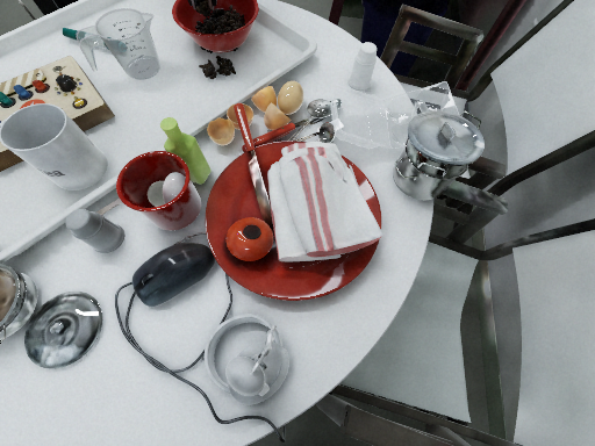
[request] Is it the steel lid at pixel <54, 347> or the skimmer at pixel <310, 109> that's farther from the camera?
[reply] I'd go with the skimmer.
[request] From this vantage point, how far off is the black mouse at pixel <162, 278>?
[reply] Its depth is about 0.366m.
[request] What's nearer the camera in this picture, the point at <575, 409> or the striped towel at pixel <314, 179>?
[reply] It looks like the striped towel at pixel <314, 179> is nearer.
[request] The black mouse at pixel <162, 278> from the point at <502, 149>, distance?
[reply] About 1.282m, straight-line.
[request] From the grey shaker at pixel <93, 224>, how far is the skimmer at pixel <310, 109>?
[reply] Straight line: 0.388m.
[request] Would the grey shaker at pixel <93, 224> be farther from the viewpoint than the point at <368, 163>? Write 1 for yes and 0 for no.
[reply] 0
